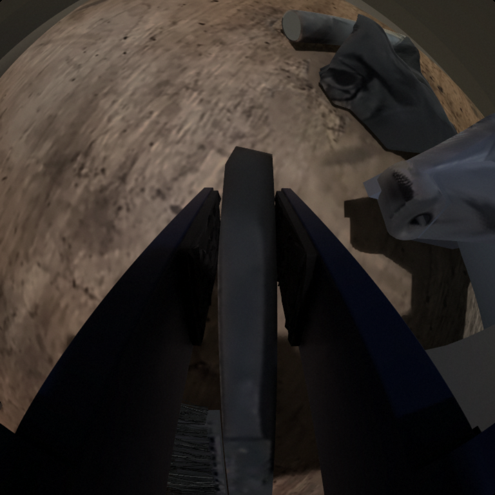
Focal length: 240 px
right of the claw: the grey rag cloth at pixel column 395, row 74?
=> Yes.
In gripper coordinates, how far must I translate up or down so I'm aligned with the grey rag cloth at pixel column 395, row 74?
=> 3.5 inches up.
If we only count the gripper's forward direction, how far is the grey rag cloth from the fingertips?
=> Approximately 2.7 inches.
